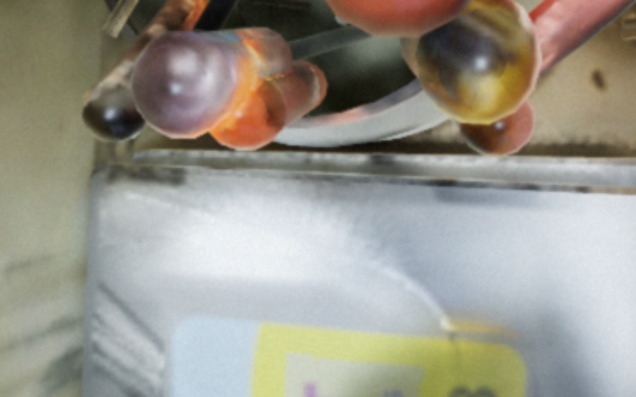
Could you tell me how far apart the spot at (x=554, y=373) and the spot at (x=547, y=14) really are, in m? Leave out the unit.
0.134
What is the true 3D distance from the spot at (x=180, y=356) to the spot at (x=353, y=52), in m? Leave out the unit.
0.127
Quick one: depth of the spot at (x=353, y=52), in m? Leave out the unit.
0.479
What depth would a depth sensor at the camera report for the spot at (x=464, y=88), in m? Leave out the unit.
0.275
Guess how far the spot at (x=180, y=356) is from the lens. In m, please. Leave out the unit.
0.433
